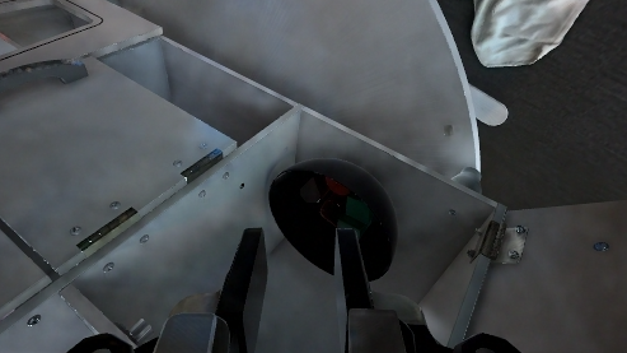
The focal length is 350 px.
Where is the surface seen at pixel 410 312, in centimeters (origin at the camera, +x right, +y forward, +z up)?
(2.3, 8.4, -3.3)

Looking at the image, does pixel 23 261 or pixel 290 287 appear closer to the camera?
pixel 23 261

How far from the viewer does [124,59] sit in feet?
1.518

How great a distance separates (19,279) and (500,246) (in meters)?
0.369

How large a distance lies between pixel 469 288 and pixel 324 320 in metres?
0.293

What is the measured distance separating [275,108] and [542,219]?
1.021 ft

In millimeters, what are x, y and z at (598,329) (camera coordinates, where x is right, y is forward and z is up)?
(173, 214, -93)

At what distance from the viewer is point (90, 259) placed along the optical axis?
256 millimetres

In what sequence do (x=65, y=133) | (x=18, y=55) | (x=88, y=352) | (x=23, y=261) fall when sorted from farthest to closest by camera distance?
(x=18, y=55)
(x=65, y=133)
(x=23, y=261)
(x=88, y=352)

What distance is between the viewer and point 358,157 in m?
0.412

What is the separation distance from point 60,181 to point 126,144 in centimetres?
6.2

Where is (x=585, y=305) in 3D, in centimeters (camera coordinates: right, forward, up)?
(17.8, 23.0, -8.4)

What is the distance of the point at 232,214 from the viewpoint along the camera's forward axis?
15.78 inches

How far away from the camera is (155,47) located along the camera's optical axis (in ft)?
1.625

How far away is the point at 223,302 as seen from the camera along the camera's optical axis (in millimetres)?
84

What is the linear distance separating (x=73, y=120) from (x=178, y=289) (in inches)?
8.05

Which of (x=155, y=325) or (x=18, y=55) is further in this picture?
(x=18, y=55)

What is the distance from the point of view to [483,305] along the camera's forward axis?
0.272 meters

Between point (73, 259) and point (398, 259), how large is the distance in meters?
0.371

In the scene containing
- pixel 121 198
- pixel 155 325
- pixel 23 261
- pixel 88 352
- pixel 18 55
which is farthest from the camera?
pixel 18 55

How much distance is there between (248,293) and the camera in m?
0.088

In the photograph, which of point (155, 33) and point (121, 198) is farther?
point (155, 33)

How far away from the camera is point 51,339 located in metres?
0.254
